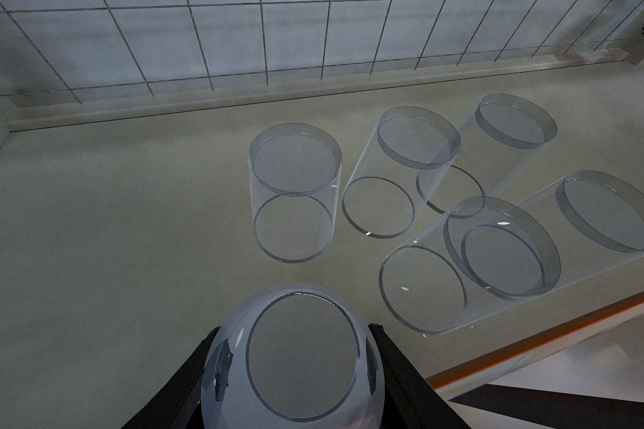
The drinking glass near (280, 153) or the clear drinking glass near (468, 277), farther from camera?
The drinking glass.

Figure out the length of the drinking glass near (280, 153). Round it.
Roughly 10 cm.

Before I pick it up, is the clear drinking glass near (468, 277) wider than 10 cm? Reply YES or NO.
NO.

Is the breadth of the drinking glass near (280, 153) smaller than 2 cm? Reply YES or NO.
NO.

